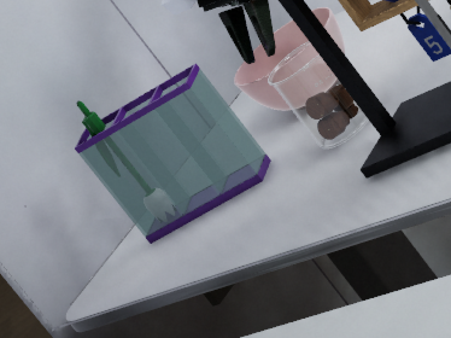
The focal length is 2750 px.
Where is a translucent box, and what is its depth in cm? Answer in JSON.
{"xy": [200, 167], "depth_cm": 321.0}
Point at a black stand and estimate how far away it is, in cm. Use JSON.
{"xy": [431, 123], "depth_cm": 296.4}
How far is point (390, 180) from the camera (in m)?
2.945
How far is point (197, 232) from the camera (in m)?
3.201
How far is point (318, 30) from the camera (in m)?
2.989
